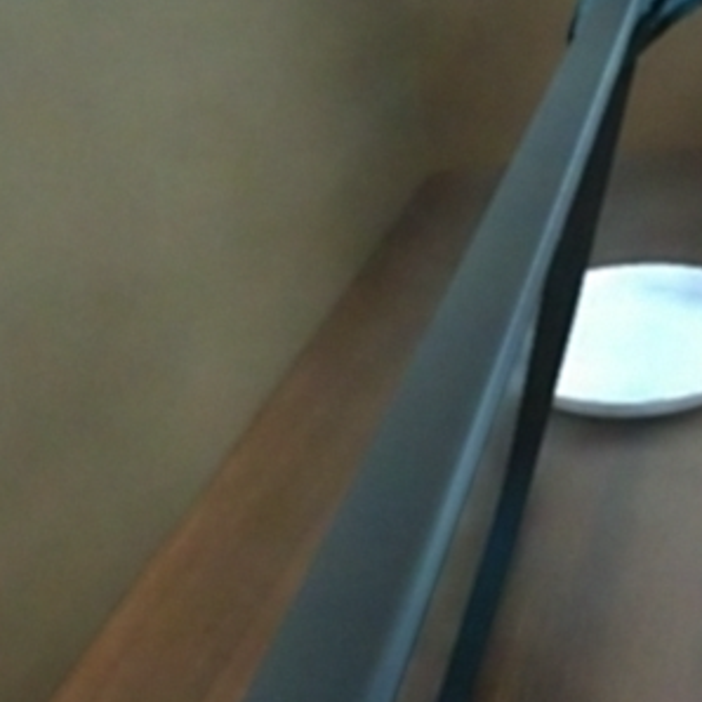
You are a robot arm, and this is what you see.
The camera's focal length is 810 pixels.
Input: Which is at a greater distance from the camera, the point at x=257, y=215 or the point at x=326, y=10?
Output: I think the point at x=326, y=10.
Input: Is the white plate near x=656, y=354 further back in the scene than the point at x=347, y=580?
Output: Yes
Input: Let me check the distance from the white plate near x=656, y=354 to the point at x=326, y=10.
Output: It comes to 410 millimetres.
